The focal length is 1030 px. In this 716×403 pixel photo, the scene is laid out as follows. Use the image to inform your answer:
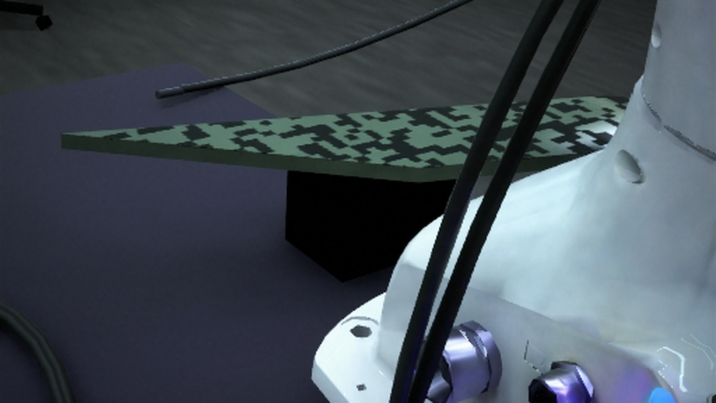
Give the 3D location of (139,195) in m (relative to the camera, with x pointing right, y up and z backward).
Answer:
(-0.120, 0.003, -0.568)

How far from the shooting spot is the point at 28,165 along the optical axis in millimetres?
592

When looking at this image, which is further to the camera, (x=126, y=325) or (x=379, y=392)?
(x=126, y=325)

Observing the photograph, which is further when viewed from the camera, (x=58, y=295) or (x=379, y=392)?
(x=58, y=295)

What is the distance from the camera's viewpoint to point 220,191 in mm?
578

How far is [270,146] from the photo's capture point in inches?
18.70

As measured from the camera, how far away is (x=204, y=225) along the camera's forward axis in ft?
1.774

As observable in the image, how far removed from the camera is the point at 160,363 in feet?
1.416

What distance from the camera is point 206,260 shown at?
0.509 metres

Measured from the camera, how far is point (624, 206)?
28.0 cm

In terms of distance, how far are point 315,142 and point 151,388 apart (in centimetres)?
13.8

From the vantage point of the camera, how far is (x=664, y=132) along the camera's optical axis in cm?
26.8

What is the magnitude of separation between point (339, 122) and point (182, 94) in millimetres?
223

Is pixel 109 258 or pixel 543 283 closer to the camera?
pixel 543 283

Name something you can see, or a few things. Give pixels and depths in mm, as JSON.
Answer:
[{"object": "camouflage board", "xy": [369, 142], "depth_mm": 488}]

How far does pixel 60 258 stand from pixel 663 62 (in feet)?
1.085

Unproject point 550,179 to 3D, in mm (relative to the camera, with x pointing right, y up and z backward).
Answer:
(62, 7, -332)
